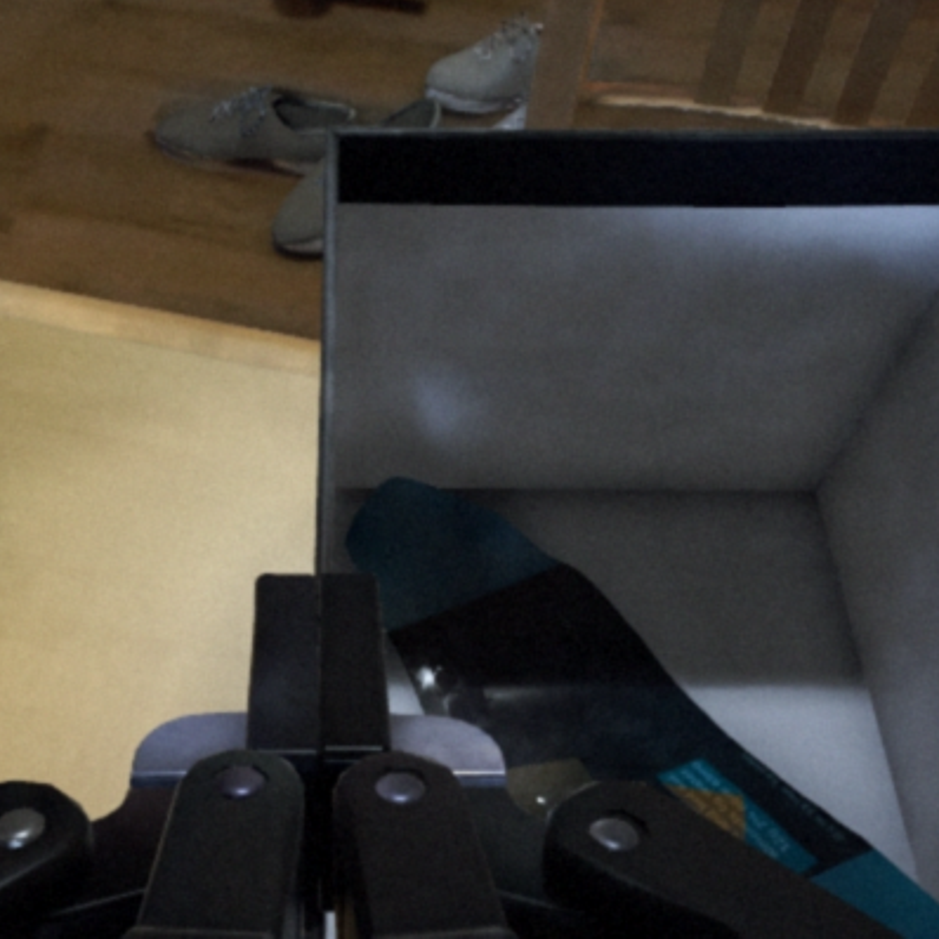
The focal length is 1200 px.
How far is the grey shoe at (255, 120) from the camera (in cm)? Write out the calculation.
Real size ~ 11.0 cm
Edge pixels: (254, 172), (257, 87)
Size in the image = sqrt((257 - 254)**2 + (172 - 87)**2) = 85 px
Depth = focal length * real size / size in the image = 1200 * 11.0 / 85 = 155.3 cm
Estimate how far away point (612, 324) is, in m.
0.241
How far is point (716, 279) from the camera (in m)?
0.230
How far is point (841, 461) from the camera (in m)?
0.274
